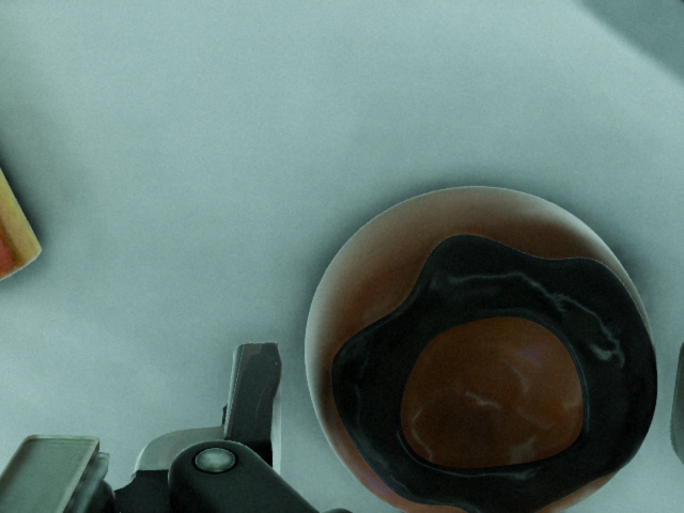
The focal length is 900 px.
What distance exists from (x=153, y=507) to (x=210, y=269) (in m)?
0.060

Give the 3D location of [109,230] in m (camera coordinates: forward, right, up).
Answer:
(0.163, -0.042, 0.005)

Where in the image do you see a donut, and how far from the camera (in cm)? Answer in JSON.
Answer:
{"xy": [453, 344], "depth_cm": 14.8}

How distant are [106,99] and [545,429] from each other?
9.4cm

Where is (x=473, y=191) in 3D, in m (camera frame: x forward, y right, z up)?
(0.156, 0.023, 0.011)

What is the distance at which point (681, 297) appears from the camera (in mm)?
171

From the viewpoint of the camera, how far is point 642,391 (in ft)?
0.486

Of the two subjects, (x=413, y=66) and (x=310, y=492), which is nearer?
(x=413, y=66)

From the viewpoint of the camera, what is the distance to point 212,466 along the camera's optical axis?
4.42 inches

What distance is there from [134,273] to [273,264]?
0.085ft

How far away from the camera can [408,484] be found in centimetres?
15.2

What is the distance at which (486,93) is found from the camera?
158 mm

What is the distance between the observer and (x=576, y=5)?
154 mm

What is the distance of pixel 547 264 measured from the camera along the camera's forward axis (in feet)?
0.467

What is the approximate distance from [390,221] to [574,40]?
0.145 ft

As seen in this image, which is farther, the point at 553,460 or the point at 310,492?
the point at 310,492

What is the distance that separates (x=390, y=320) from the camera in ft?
0.472

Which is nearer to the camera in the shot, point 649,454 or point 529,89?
point 529,89
